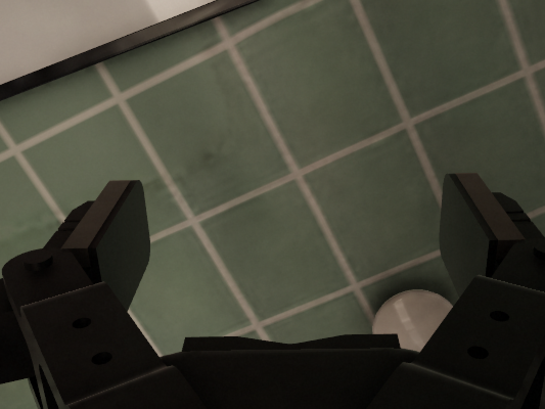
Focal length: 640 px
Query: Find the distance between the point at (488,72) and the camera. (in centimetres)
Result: About 19.1 cm from the camera.
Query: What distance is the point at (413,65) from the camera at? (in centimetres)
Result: I'd say 19.1 cm.
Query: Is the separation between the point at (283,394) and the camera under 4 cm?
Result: No.
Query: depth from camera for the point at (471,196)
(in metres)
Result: 0.134 m.
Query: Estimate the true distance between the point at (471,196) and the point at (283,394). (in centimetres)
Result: About 7.2 cm, straight-line.
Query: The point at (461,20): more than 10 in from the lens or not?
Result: No.
